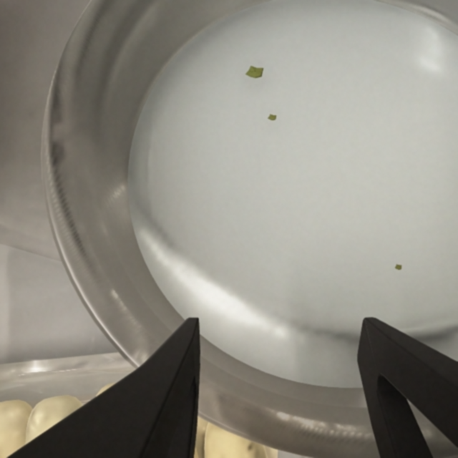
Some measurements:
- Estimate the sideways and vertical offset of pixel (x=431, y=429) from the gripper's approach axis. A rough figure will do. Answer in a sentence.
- To line the gripper up with pixel (x=431, y=429) in its own frame, it should move 5 centimetres right and 4 centimetres down.
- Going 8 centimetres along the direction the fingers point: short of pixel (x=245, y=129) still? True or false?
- true
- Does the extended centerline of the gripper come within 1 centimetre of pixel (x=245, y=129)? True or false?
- false
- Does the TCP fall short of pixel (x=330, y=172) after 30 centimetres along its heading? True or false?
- false
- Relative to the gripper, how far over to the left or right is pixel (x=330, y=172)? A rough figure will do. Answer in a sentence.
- Laterally, pixel (x=330, y=172) lies away from the gripper tips by 4 centimetres right.
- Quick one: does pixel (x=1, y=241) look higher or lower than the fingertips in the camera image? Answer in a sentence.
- Pixel (x=1, y=241) is higher in the camera image.
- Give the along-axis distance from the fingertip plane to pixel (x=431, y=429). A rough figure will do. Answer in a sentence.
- Moving straight along its axis, the tool tip reaches the level of pixel (x=431, y=429) after 1 centimetre.
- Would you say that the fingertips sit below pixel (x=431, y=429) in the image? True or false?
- False.
